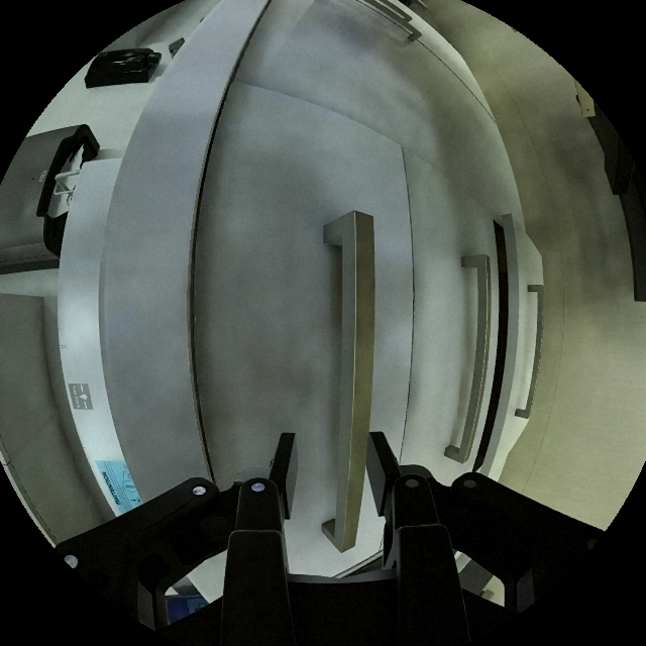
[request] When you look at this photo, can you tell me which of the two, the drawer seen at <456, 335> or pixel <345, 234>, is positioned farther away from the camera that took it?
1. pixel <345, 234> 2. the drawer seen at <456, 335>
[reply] 2.
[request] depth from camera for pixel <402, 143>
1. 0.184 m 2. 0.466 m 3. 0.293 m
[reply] 1.
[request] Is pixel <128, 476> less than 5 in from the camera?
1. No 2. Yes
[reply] 1.
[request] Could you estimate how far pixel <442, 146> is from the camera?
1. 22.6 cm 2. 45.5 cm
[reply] 1.
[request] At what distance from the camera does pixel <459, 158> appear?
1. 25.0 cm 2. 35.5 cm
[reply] 1.
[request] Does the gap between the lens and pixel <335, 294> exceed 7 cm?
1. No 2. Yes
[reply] 2.
